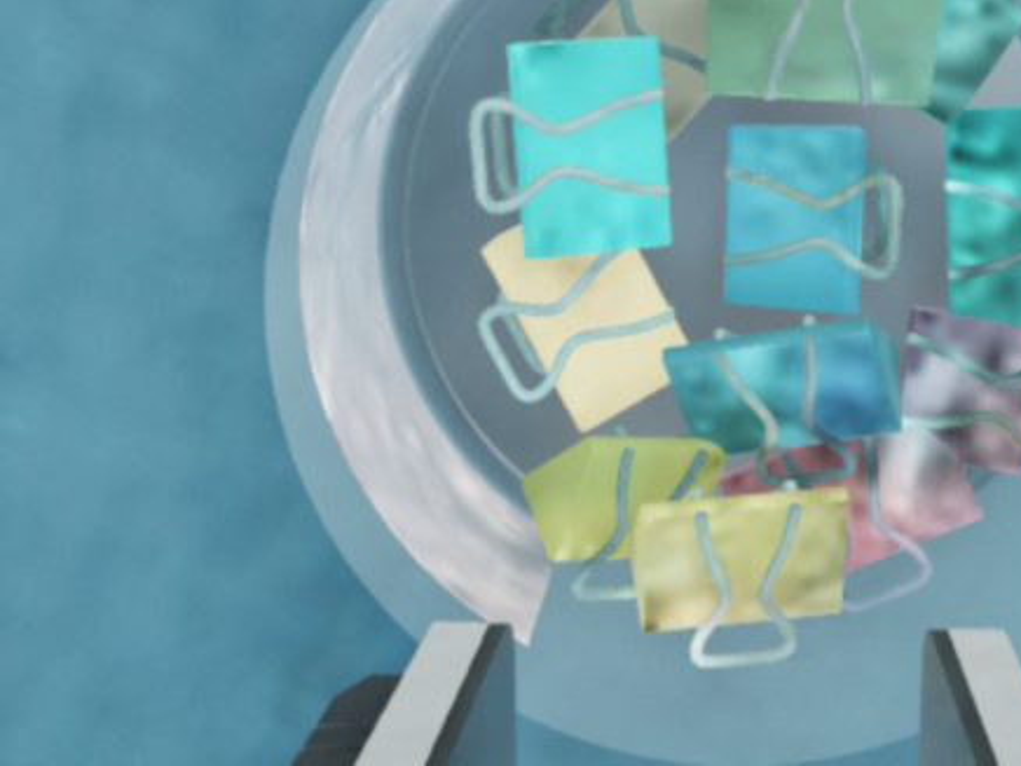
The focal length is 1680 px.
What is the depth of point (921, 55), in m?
0.205
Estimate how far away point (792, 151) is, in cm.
22.2
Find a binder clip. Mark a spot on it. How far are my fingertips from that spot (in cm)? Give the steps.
Where the fingertips would meet: pixel (717, 751), depth ≈ 14.9 cm
Binder clip: pixel (759, 537), depth ≈ 21.0 cm
Forward = object depth − fingertip depth = 21.0 − 14.9 = 6.1 cm
Right of the fingertips ≈ 0.4 cm
Down from the fingertips ≈ -1.2 cm
Straight-line distance = √(forward² + right² + down²) = √(6.1² + 0.4² + (-1.2)²) = 6.2 cm
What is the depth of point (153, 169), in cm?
23.6
